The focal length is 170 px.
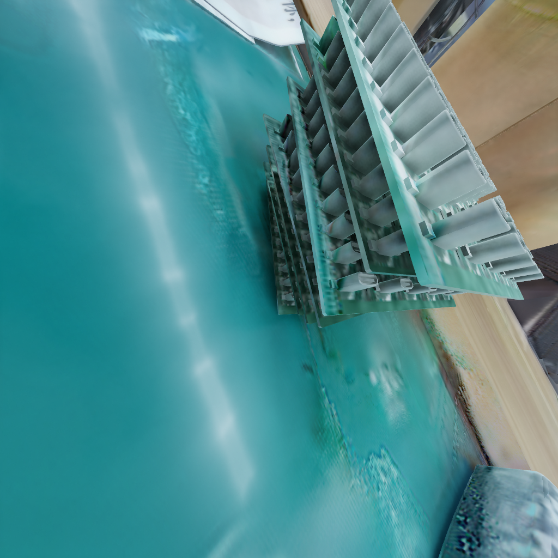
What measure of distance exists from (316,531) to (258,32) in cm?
32.2

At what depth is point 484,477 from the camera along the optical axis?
118 mm

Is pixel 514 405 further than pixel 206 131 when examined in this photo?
Yes

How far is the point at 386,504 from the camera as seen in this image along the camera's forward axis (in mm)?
83

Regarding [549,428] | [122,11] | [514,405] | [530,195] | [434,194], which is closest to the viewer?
[434,194]

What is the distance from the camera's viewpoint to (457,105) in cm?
15.2

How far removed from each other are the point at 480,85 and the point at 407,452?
29.3 centimetres

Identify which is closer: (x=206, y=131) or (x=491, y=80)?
(x=206, y=131)

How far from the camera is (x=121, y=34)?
8.0 cm

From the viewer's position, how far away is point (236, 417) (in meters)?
0.061

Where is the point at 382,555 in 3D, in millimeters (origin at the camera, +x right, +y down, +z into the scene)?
(47, 124, 74)

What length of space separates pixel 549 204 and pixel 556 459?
0.257m

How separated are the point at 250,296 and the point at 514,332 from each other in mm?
399

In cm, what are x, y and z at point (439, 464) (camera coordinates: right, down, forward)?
(10.9, 12.6, 11.2)

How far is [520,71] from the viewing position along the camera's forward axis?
11.9 centimetres

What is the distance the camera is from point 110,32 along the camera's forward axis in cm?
7.7

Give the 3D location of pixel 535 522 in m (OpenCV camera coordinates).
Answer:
(0.135, 0.128, 0.087)

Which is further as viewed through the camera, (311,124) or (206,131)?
(206,131)

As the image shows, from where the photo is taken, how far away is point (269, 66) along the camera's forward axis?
0.144m

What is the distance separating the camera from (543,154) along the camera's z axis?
0.347ft

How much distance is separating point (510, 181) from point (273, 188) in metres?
0.177

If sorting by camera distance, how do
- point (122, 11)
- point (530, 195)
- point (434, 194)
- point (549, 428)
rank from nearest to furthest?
point (434, 194)
point (122, 11)
point (530, 195)
point (549, 428)

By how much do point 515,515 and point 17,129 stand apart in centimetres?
28.4
